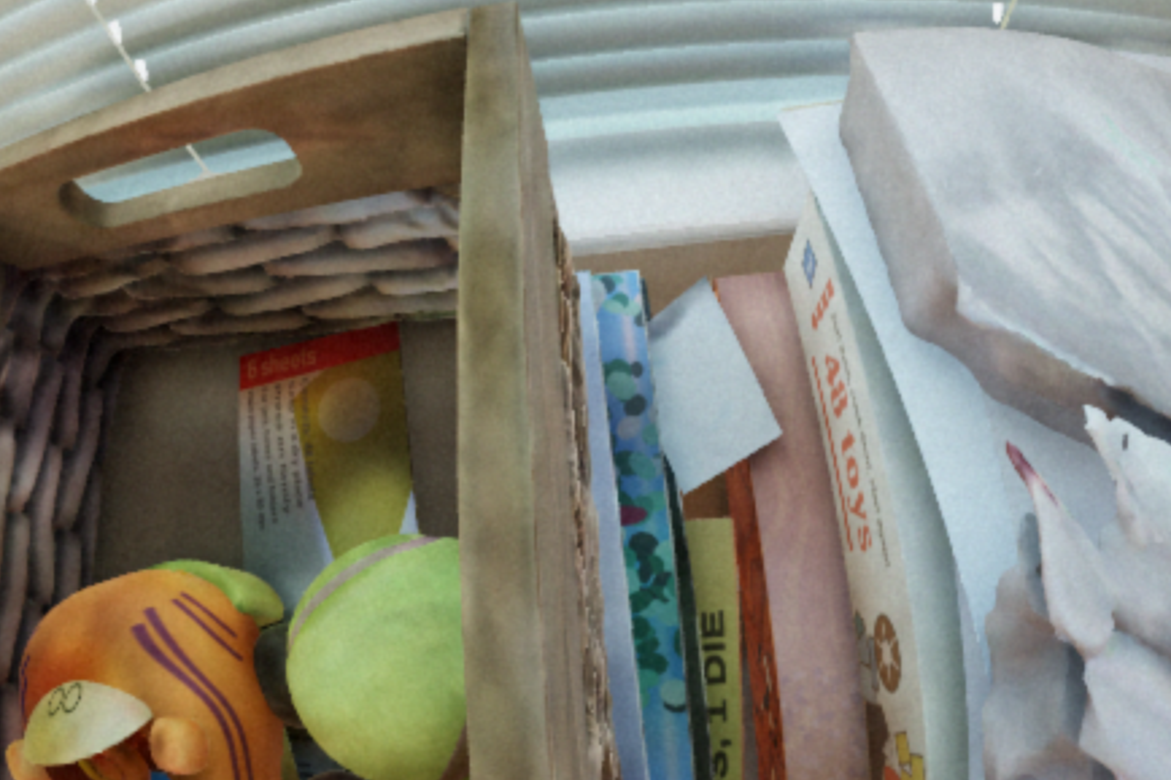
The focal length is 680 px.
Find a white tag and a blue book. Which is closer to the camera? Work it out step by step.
White tag: pixel (729, 422), depth ≈ 21.0 cm
Blue book: pixel (673, 735), depth ≈ 16.2 cm
Comparison: 16.2 < 21.0
Answer: blue book
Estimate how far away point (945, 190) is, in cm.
13.1
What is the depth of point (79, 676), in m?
0.116
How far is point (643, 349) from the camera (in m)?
0.221
